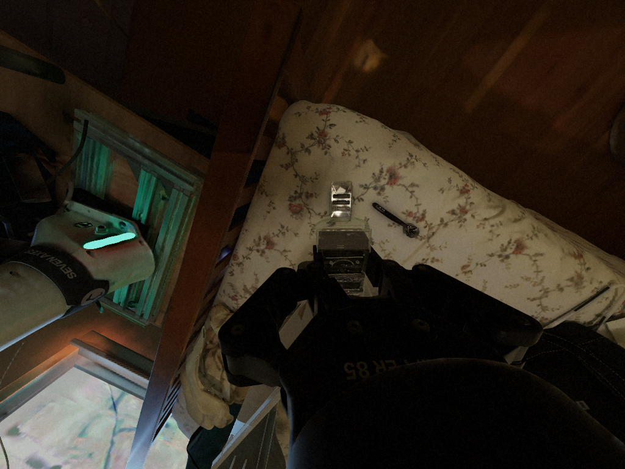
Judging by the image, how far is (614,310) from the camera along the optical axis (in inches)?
17.89

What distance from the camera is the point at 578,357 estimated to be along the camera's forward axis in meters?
0.43

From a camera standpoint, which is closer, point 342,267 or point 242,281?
point 342,267

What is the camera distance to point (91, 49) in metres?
0.93

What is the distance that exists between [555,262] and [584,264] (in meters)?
0.08

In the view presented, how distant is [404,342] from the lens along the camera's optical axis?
0.07 meters

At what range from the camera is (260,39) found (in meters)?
0.25

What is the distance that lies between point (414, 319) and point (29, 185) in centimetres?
61.5

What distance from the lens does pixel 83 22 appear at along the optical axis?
85.1cm

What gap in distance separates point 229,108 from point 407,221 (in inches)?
16.08

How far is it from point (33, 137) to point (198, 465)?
2.946ft

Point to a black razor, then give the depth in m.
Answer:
[414,232], 0.409 m

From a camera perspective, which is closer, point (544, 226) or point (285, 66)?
point (285, 66)

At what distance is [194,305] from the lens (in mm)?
423

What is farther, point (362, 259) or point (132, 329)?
point (132, 329)

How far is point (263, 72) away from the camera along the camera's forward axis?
26.2cm

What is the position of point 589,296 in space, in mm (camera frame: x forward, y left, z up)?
(460, -691, -155)

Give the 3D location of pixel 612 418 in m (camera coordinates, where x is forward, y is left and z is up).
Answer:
(0.378, -0.615, -0.377)
